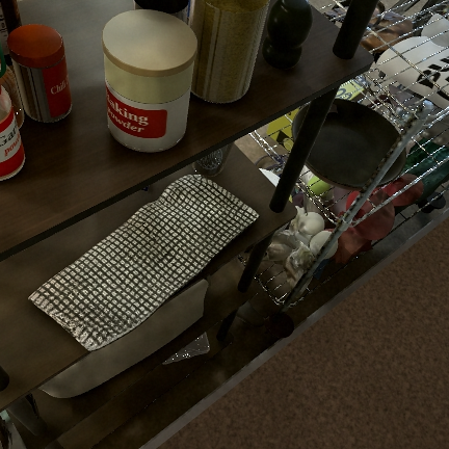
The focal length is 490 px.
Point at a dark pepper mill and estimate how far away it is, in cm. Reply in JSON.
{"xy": [279, 52], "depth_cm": 55.4}
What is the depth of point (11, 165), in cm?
42.1
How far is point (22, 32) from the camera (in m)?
0.423
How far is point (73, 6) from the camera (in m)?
0.577
